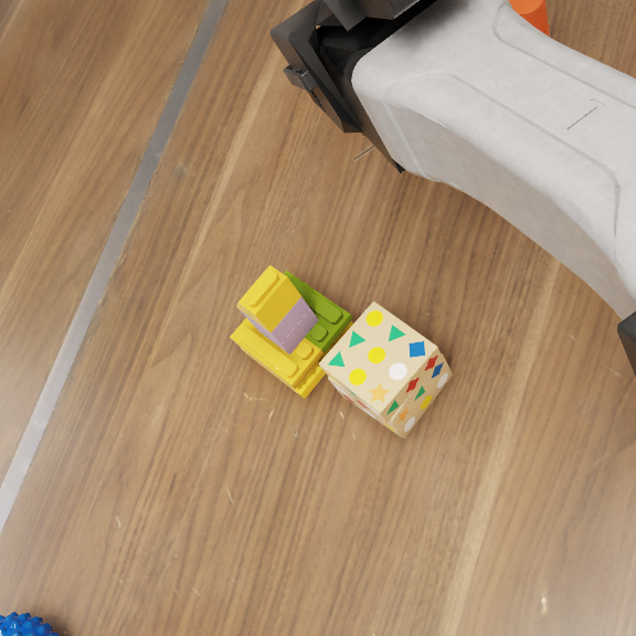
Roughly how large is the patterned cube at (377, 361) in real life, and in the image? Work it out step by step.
True size ≈ 7.7 cm
Edges: (342, 335), (431, 402)
Apparent size = √((431 - 342)² + (402 - 335)²) = 111 px
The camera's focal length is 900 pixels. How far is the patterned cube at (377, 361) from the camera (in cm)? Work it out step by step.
Depth = focal length × true size / apparent size = 900 × 7.7 / 111 = 62.4 cm
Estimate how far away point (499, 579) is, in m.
0.550
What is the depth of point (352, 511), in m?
0.600
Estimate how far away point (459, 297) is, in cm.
63.8
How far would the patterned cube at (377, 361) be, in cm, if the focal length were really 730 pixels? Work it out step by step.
Depth = focal length × true size / apparent size = 730 × 7.7 / 111 = 50.6 cm
